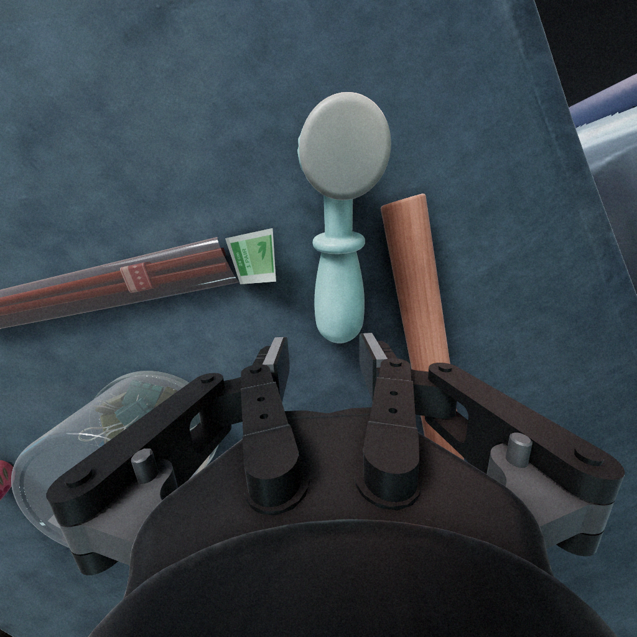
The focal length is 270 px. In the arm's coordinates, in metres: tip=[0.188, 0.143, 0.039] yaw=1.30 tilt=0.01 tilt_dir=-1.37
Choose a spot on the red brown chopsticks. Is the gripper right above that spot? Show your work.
Red brown chopsticks: pixel (68, 288)
Going straight down, the gripper lands at: (323, 328)
Error right in the picture: about -0.166 m
Error up in the picture: about 0.039 m
Picture right, in the arm's axes = (cos(yaw), sin(yaw)) = (cos(1.30), sin(1.30)) = (0.267, 0.964)
Picture up, in the arm's axes = (-sin(yaw), cos(yaw)) = (-0.964, 0.267)
Move = error right * picture right + error up * picture up = -0.166 * (0.267, 0.964) + 0.039 * (-0.964, 0.267) = (-0.082, -0.150) m
Target = tip + move = (0.188, 0.143) + (-0.082, -0.150) = (0.106, -0.007) m
Length of the move = sqrt((-0.082)^2 + (-0.150)^2) = 0.171 m
Lined up (within 0.02 m)? 0.171 >= 0.02, so no
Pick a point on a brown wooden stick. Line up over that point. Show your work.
Brown wooden stick: pixel (421, 318)
Going straight down, the gripper lands at: (323, 328)
Error right in the picture: about 0.060 m
Error up in the picture: about 0.013 m
Picture right, in the arm's axes = (cos(yaw), sin(yaw)) = (cos(1.30), sin(1.30)) = (0.267, 0.964)
Picture up, in the arm's axes = (-sin(yaw), cos(yaw)) = (-0.964, 0.267)
Move = error right * picture right + error up * picture up = 0.060 * (0.267, 0.964) + 0.013 * (-0.964, 0.267) = (0.003, 0.061) m
Target = tip + move = (0.188, 0.143) + (0.003, 0.061) = (0.191, 0.204) m
Length of the move = sqrt(0.003^2 + 0.061^2) = 0.061 m
Lined up before moving (within 0.02 m)? 0.061 >= 0.02, so no
